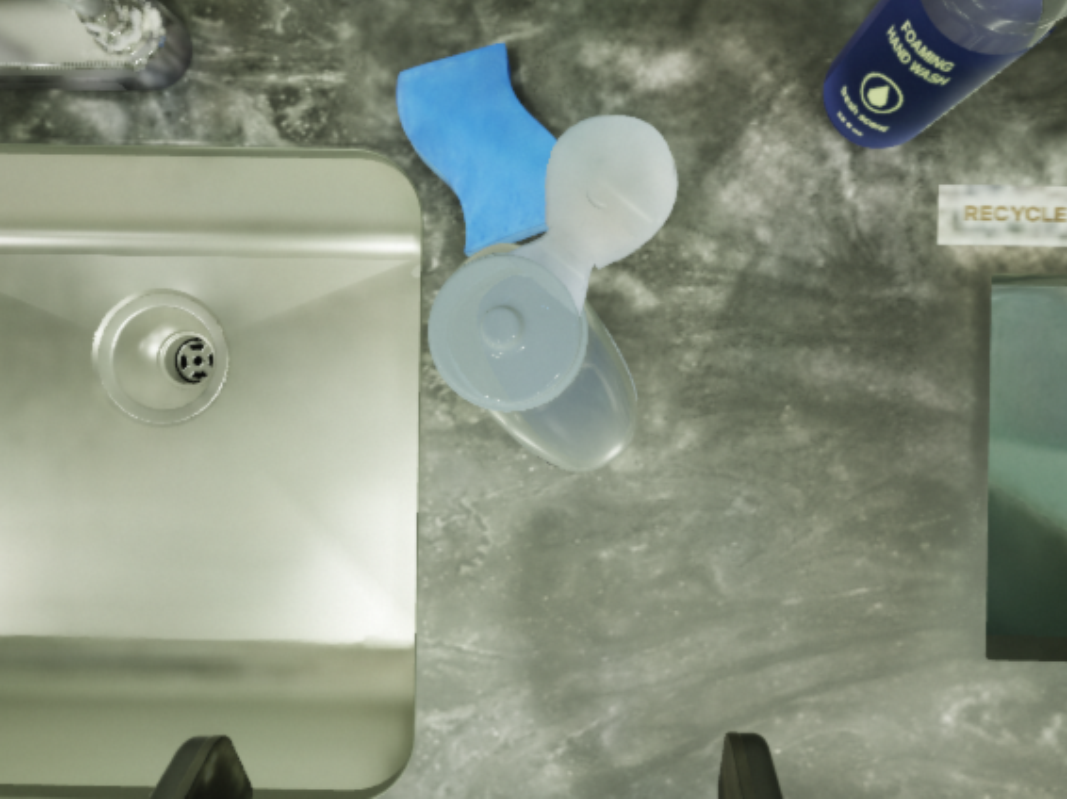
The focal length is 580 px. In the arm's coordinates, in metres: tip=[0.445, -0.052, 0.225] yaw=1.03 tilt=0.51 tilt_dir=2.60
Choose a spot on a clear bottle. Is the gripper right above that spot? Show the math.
Clear bottle: pixel (491, 343)
Where the gripper would land: (552, 491)
Offset right in the picture ≈ 0.001 m
Offset up in the picture ≈ 0.070 m
Picture right, in the arm's axes = (cos(yaw), sin(yaw)) = (cos(1.03), sin(1.03)) = (0.515, 0.857)
Picture up, in the arm's axes = (-sin(yaw), cos(yaw)) = (-0.857, 0.515)
Move = offset right × picture right + offset up × picture up = 0.001 × (0.515, 0.857) + 0.070 × (-0.857, 0.515) = (-0.059, 0.037) m
New position = tip + move = (0.445, -0.052) + (-0.059, 0.037) = (0.386, -0.015) m
Distance to move = √((-0.059)² + 0.037²) = 0.070 m
Lined up (within 0.02 m)? 0.070 ≥ 0.02, so no
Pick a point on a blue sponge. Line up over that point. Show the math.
Blue sponge: pixel (496, 140)
Where the gripper would land: (552, 491)
Offset right in the picture ≈ -0.030 m
Offset up in the picture ≈ 0.203 m
Picture right, in the arm's axes = (cos(yaw), sin(yaw)) = (cos(1.03), sin(1.03)) = (0.515, 0.857)
Picture up, in the arm's axes = (-sin(yaw), cos(yaw)) = (-0.857, 0.515)
Move = offset right × picture right + offset up × picture up = -0.030 × (0.515, 0.857) + 0.203 × (-0.857, 0.515) = (-0.189, 0.079) m
New position = tip + move = (0.445, -0.052) + (-0.189, 0.079) = (0.256, 0.027) m
Distance to move = √((-0.189)² + 0.079²) = 0.205 m
Lined up already (within 0.02 m)? 0.205 ≥ 0.02, so no
